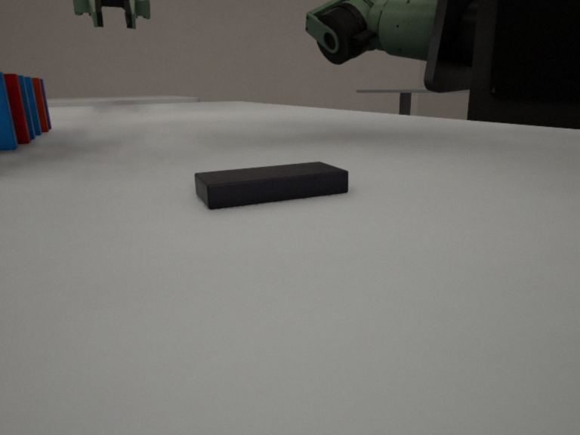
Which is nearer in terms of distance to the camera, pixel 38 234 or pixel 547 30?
pixel 38 234

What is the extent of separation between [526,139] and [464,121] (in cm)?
12.9

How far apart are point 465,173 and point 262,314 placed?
12.4 centimetres

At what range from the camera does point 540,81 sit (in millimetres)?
433

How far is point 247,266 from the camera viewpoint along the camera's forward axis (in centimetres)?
8.2

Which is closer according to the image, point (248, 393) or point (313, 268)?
point (248, 393)

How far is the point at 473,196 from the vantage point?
0.128 m

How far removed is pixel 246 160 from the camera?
0.202 meters

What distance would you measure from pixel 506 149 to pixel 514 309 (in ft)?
0.573

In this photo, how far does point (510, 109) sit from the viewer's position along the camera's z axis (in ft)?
1.557

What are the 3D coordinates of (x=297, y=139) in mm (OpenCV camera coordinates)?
(5, -51, 279)

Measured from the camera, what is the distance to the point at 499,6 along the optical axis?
0.466 meters

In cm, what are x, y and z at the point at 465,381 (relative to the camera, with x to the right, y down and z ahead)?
(2.0, 1.9, 4.9)

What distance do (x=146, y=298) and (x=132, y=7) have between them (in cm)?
69.1

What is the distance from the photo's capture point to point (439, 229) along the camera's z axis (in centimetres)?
10.0

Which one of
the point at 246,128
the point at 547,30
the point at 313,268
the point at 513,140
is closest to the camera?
the point at 313,268

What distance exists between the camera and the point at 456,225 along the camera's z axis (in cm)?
10.2

